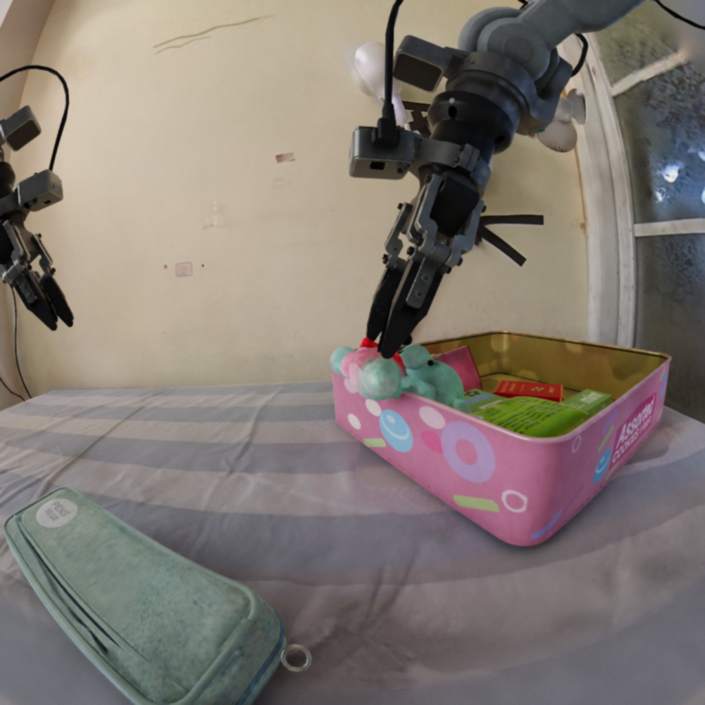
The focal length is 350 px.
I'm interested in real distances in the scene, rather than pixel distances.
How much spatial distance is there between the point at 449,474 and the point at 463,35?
358 mm

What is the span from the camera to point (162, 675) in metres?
0.06

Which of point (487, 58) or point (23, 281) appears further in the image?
point (23, 281)

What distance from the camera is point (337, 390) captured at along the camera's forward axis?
363 mm

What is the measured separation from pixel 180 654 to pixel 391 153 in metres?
0.28

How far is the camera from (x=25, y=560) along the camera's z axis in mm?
98

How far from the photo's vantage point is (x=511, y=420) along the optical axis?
0.703ft

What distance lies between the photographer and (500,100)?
0.636 feet

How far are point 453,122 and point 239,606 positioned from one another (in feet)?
0.97

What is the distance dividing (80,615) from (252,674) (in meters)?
0.07

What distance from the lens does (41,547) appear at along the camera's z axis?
107 mm

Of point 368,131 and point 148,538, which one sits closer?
point 148,538

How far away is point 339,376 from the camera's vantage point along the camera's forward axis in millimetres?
354

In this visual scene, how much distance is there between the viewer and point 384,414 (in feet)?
0.92

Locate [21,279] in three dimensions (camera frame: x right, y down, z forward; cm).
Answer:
(-30.4, -6.7, 21.1)

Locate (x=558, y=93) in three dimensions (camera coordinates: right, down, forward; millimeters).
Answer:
(182, -229, 208)

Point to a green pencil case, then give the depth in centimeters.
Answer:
[185,657], 7.2 centimeters

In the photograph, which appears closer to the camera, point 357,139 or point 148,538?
point 148,538
